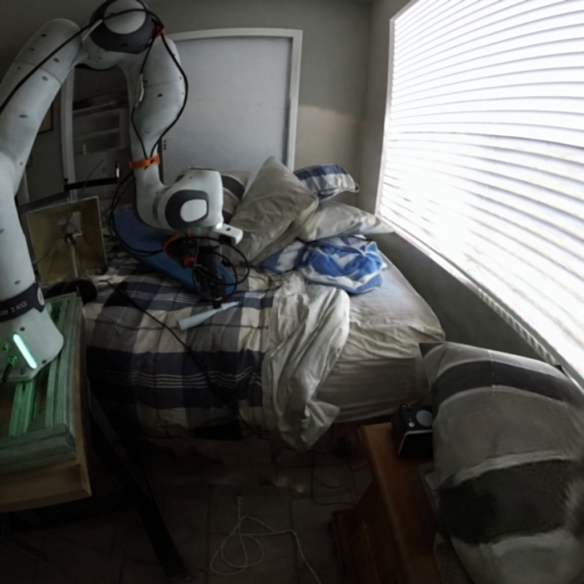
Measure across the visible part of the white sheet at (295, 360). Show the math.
Actual size ≈ 18.6 cm
Opposite edges: (264, 357), (334, 365)
Apparent size = √((334 - 264)² + (365 - 357)²) = 70 px
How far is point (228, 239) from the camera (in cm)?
64.2
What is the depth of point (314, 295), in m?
0.901
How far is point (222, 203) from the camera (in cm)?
63.6
